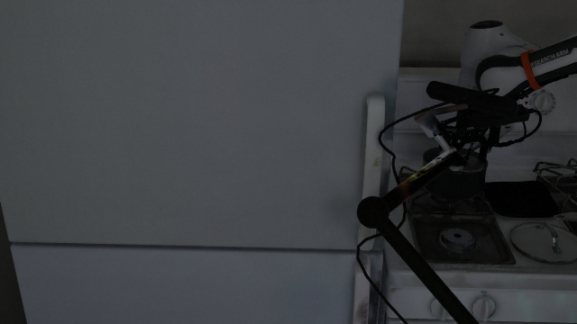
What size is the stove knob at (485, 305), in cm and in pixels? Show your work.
Actual size: about 5.4 cm
Opposite edges: (475, 316), (492, 299)
Apparent size = sqrt((492 - 475)^2 + (316 - 299)^2) = 24 px
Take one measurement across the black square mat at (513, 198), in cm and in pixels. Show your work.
Actual size: about 17.6 cm
Opposite edges: (487, 198), (552, 198)
Apparent size = 552 - 487 = 65 px
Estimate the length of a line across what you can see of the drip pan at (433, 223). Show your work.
Actual size: about 22.2 cm
Opposite edges: (413, 238), (505, 240)
Apparent size = sqrt((505 - 413)^2 + (240 - 238)^2) = 92 px
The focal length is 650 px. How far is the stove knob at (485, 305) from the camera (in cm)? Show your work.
Depth = focal length * actual size / apparent size = 650 * 5.4 / 24 = 146.3 cm
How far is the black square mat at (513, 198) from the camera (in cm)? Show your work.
Depth = focal length * actual size / apparent size = 650 * 17.6 / 65 = 176.0 cm
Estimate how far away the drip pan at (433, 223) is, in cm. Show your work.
Depth = focal length * actual size / apparent size = 650 * 22.2 / 92 = 156.8 cm
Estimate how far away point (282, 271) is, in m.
1.318
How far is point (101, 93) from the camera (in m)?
1.161
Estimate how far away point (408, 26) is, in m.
1.965
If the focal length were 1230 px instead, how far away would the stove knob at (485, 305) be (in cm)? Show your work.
Depth = focal length * actual size / apparent size = 1230 * 5.4 / 24 = 276.8 cm
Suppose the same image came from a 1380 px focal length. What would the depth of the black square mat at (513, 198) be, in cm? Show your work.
Depth = focal length * actual size / apparent size = 1380 * 17.6 / 65 = 373.7 cm
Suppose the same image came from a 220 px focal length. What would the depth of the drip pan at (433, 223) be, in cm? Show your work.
Depth = focal length * actual size / apparent size = 220 * 22.2 / 92 = 53.1 cm
